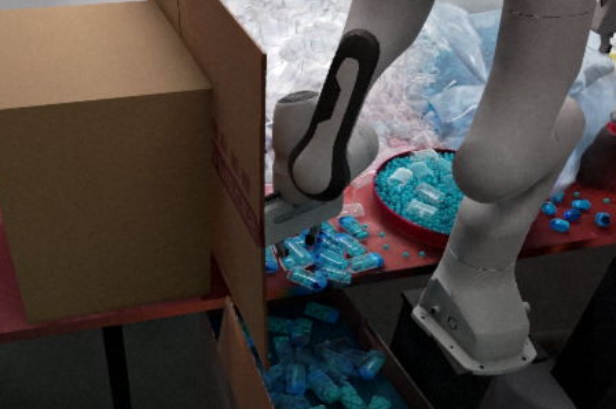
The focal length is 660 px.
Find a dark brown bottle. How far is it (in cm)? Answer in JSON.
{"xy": [605, 157], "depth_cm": 143.3}
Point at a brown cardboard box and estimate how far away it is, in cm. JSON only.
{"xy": [226, 40], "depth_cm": 81.1}
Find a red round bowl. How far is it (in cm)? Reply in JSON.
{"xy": [404, 225], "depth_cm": 131.0}
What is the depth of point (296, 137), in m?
1.070
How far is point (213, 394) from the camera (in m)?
1.393
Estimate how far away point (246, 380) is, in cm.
111.2
